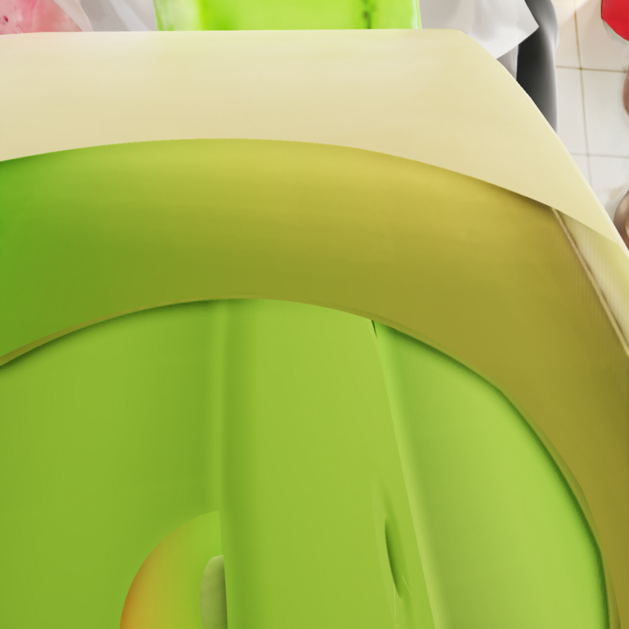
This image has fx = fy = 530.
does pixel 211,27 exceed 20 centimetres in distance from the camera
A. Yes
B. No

B. No

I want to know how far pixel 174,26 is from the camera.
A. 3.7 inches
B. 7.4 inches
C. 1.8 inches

A. 3.7 inches

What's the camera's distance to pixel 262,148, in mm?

25 millimetres.

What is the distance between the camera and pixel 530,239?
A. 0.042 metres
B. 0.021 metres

B. 0.021 metres

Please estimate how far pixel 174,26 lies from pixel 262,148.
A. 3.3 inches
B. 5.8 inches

A. 3.3 inches

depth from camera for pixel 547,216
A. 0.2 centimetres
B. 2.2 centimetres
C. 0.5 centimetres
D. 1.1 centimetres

B. 2.2 centimetres

